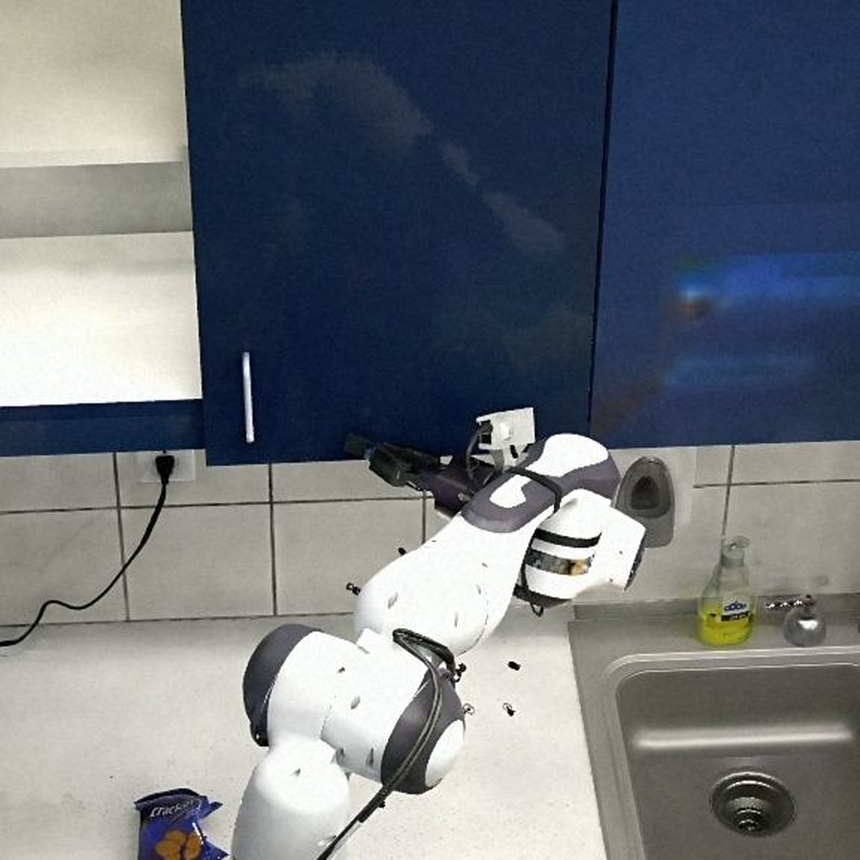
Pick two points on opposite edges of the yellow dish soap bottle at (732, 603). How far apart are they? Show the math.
Real size: about 7.5 cm
Edges: (698, 603), (755, 603)
Size in the image = 755 - 698 = 57 px
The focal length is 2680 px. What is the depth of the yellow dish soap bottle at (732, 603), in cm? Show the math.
Distance = focal length * real size / size in the image = 2680 * 7.5 / 57 = 352.6 cm
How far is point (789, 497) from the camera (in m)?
3.559
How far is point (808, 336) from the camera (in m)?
2.930
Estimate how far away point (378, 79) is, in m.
2.710
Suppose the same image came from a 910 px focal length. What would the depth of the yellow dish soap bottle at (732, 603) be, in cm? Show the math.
Distance = focal length * real size / size in the image = 910 * 7.5 / 57 = 119.7 cm
